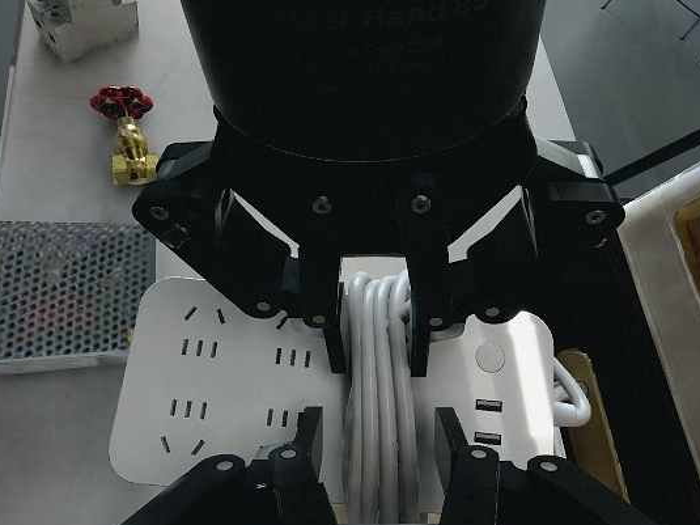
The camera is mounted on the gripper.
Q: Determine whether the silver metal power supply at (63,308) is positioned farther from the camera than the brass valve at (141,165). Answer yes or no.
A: No
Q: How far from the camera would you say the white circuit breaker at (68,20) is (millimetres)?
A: 403 mm
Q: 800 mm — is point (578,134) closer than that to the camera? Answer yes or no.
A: No
